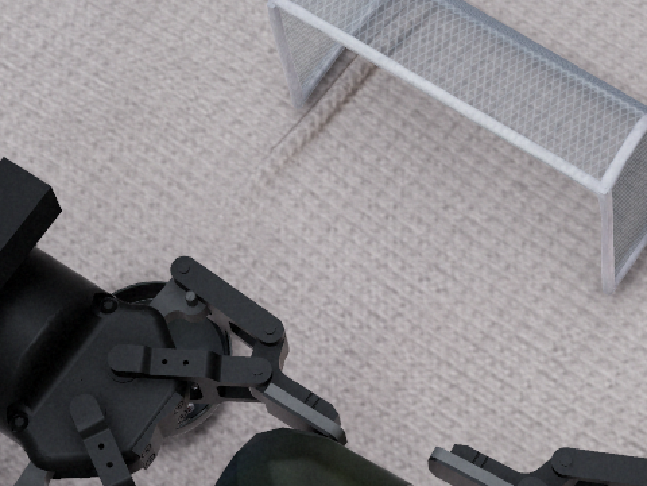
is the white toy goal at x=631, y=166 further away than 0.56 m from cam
Yes.
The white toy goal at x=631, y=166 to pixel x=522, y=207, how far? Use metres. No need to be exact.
0.1
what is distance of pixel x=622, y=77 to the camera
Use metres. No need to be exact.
1.4
